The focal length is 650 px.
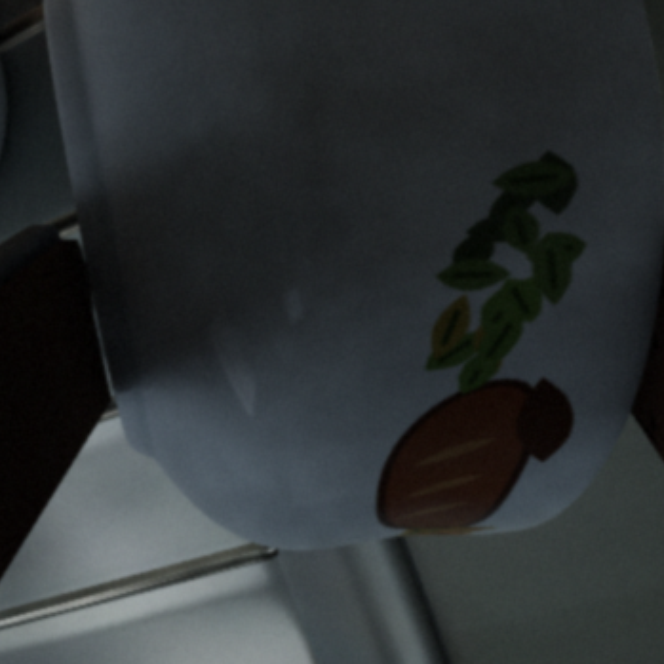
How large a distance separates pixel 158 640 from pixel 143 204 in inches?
13.18

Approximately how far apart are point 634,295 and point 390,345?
3.0 cm

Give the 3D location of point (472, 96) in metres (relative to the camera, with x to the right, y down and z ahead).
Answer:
(0.015, -0.026, 0.069)

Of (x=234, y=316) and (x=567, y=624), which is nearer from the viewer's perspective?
(x=234, y=316)

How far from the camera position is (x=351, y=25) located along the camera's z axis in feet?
0.221

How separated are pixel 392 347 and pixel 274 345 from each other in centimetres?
1.3

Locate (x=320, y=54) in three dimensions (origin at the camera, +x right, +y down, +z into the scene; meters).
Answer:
(-0.001, -0.029, 0.067)

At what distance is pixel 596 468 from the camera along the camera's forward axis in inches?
3.62

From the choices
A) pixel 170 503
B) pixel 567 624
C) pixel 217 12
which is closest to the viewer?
pixel 217 12

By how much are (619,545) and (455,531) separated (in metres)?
0.198

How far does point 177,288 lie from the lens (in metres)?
0.075

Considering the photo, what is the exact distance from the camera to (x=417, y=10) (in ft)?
0.225

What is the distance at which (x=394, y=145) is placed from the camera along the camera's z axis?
6.8 cm

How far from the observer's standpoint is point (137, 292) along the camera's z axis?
0.265 ft

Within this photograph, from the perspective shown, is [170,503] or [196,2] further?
[170,503]

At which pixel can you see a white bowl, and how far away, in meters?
(425, 92), 0.068 meters

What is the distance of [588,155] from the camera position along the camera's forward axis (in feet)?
0.230

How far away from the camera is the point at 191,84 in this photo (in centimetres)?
6.9
